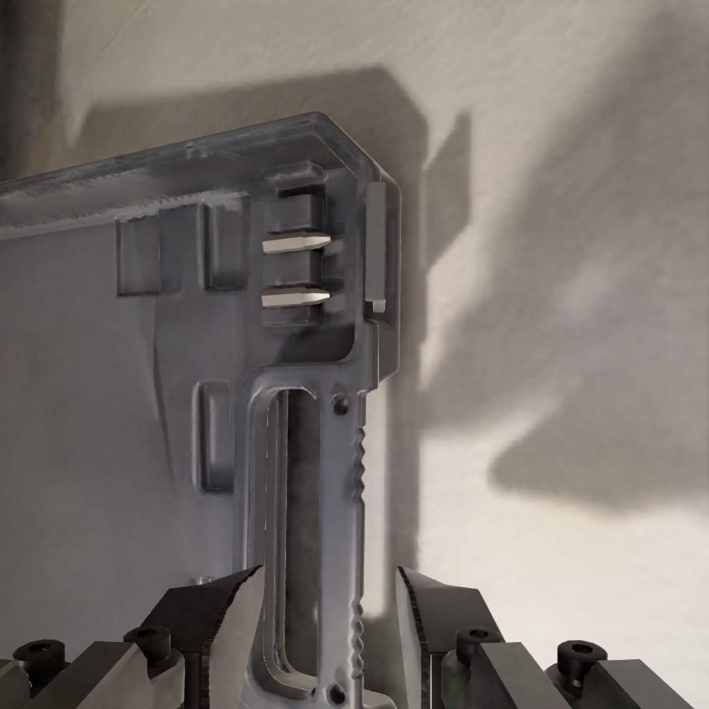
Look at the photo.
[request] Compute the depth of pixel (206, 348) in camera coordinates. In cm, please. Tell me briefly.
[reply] The depth of pixel (206, 348) is 24.7 centimeters.
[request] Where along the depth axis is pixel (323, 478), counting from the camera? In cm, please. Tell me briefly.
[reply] The camera depth at pixel (323, 478) is 18.9 centimeters.
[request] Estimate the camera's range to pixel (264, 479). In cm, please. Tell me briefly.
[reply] Looking through the camera, pixel (264, 479) is about 20.8 centimeters away.
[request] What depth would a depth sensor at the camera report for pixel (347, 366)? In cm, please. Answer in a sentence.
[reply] From the look of it, pixel (347, 366) is 18.8 centimeters from the camera.
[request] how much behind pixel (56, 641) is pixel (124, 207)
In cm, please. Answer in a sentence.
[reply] Along the optical axis, pixel (124, 207) is offset behind pixel (56, 641) by 18.2 centimeters.
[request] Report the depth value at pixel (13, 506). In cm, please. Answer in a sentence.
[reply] From where the picture was taken, pixel (13, 506) is about 29.5 centimeters away.
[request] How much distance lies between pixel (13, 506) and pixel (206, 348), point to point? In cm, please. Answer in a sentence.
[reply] The actual distance between pixel (13, 506) and pixel (206, 348) is close to 12.7 centimeters.
